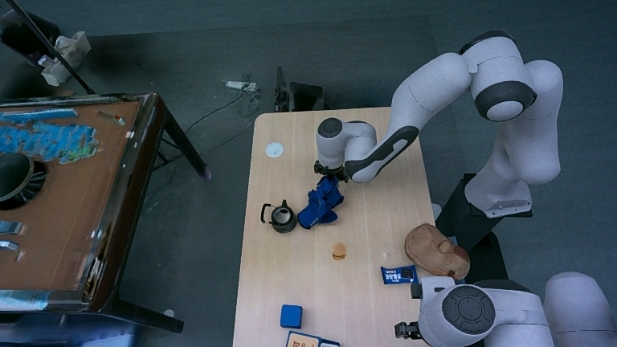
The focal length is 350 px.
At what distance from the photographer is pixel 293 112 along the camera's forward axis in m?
1.560

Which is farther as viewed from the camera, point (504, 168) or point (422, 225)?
point (422, 225)

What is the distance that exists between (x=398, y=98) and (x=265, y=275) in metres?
0.741

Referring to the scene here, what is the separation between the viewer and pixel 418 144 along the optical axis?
4.670 ft

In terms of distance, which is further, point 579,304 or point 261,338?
point 261,338

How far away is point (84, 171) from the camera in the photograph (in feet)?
4.774

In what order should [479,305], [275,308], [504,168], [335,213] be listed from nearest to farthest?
[479,305]
[504,168]
[275,308]
[335,213]

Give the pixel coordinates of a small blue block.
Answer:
(292, 319)

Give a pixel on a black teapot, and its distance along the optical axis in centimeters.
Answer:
[281, 218], 129.4 centimeters

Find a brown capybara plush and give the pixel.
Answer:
(447, 259)

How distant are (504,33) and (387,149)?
357 mm

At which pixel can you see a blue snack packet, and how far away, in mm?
[406, 271], 1156 mm

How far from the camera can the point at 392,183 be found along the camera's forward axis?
1346 millimetres

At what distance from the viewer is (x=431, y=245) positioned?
1.098 meters

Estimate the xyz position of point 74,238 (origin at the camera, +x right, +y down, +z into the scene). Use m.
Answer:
(-0.872, 0.244, 1.304)

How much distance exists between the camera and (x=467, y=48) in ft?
2.585

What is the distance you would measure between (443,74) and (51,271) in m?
1.421

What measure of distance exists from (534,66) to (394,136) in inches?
13.03

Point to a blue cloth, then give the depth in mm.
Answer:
(324, 191), 1209 mm

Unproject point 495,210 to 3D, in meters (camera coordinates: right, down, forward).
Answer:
(0.661, 0.129, 1.240)

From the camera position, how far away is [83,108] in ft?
5.366

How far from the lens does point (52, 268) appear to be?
1253 millimetres
